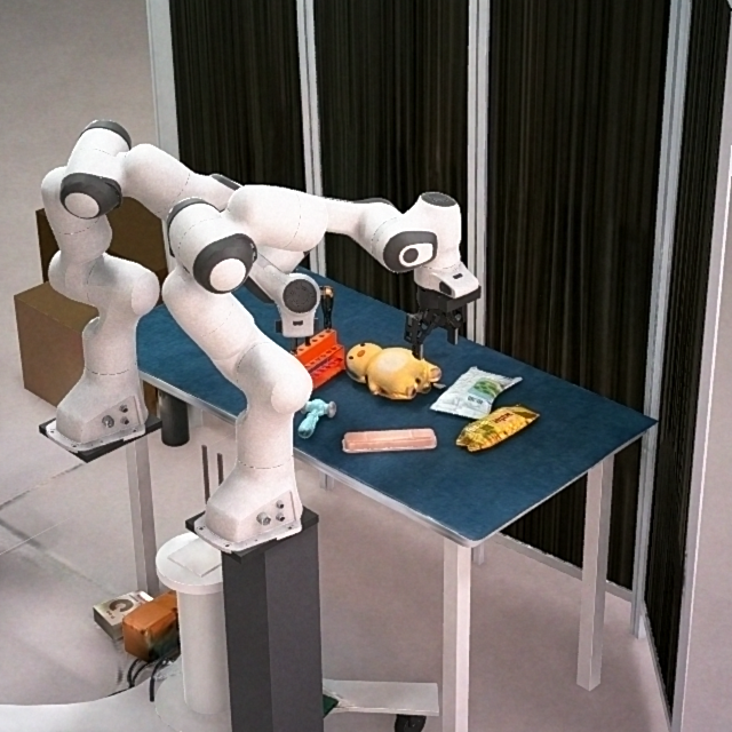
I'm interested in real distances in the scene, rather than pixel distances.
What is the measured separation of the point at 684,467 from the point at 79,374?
2075 mm

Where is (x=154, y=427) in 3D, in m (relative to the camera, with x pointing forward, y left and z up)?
(4.218, 0.453, -0.131)

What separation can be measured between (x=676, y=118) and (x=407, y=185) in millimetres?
817

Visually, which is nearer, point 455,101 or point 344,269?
point 455,101

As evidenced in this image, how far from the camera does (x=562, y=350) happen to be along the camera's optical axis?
14.915 feet

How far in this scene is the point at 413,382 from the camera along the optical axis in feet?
14.040

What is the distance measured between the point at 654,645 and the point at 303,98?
154.7 centimetres

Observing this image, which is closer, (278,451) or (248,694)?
(278,451)

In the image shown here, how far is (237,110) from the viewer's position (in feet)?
16.254

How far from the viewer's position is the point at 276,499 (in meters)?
3.835

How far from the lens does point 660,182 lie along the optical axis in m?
4.163

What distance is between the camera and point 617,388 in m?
4.486

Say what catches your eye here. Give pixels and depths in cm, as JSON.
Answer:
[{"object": "pink long box", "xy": [364, 442], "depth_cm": 413.0}, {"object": "orange rack", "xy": [317, 353], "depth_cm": 436.7}, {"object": "light blue toy hammer", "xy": [323, 407], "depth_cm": 424.3}, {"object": "white snack bag", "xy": [477, 386], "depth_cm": 430.5}, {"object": "yellow plush toy", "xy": [400, 380], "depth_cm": 426.9}, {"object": "yellow snack bag", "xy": [501, 427], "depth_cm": 416.4}]

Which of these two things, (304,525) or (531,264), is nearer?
(304,525)

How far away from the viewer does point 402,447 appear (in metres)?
4.137

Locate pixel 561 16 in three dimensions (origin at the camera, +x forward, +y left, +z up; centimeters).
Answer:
(416.4, -41.3, 74.0)

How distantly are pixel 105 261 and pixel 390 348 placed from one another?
2.257 feet

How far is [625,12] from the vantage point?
405.5cm
